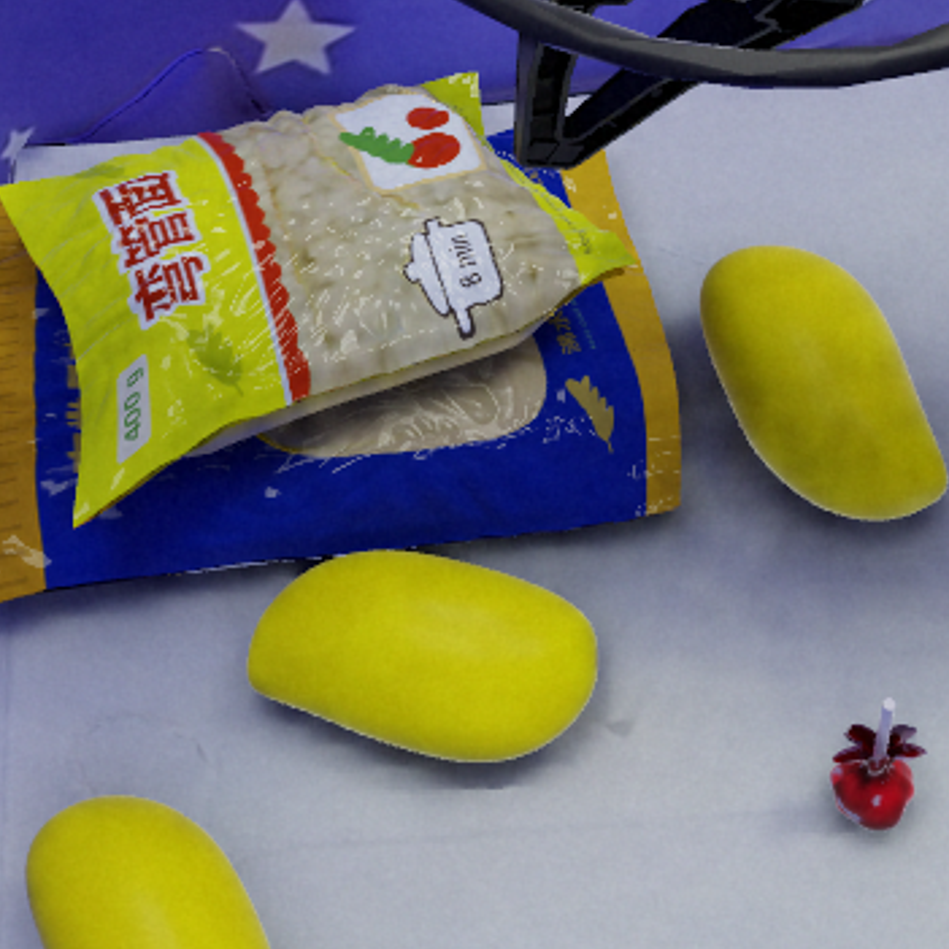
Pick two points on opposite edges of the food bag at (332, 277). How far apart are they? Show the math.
Actual size ≈ 18.4 cm
Opposite edges: (73, 347), (578, 212)
Size in the image = √((578 − 73)² + (347 − 212)²) = 523 px
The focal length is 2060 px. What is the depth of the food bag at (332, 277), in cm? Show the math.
Distance from the camera = focal length × actual size ÷ size in the image = 2060 × 18.4 ÷ 523 = 72.5 cm
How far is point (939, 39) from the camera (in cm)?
29.1
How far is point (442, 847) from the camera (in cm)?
67.1
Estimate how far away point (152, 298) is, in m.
0.69
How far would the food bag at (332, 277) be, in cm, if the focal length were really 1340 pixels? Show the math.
Distance from the camera = focal length × actual size ÷ size in the image = 1340 × 18.4 ÷ 523 = 47.1 cm
